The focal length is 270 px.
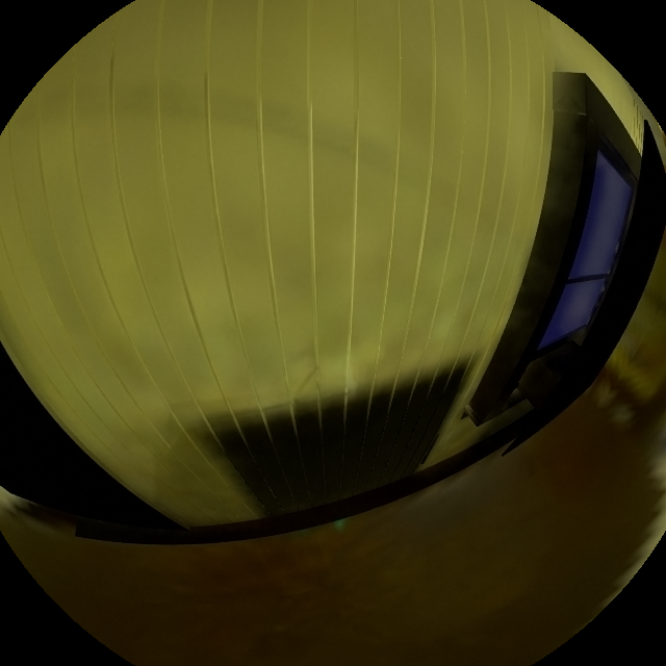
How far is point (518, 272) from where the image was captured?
2.357 feet

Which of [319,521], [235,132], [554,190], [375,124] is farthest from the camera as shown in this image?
[319,521]

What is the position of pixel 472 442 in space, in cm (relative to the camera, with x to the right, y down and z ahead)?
(99.3, 77.9, 160.5)

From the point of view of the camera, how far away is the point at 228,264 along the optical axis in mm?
454

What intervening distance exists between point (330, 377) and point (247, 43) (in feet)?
2.518

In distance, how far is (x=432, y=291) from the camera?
0.647 metres

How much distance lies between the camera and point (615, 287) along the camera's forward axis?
0.440m

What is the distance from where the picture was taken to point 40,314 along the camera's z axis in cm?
33.4

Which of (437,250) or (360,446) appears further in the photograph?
(360,446)

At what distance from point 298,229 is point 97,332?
487 mm

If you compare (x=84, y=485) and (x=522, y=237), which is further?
(x=84, y=485)

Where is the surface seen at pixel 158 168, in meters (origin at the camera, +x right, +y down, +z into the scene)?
(-0.284, -0.268, 0.311)

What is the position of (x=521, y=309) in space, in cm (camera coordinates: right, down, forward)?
(66.7, -8.3, 77.8)

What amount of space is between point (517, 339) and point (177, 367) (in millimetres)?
1073

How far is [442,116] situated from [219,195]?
18.26 inches

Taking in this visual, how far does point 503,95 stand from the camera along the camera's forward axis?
0.360 metres

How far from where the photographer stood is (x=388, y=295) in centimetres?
61.0

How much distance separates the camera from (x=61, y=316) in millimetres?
364

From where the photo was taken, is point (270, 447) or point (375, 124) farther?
point (270, 447)

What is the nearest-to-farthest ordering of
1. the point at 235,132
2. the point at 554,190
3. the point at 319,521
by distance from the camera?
1. the point at 235,132
2. the point at 554,190
3. the point at 319,521

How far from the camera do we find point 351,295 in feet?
1.887

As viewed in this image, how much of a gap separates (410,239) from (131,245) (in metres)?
0.557

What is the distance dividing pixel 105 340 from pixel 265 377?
0.402m
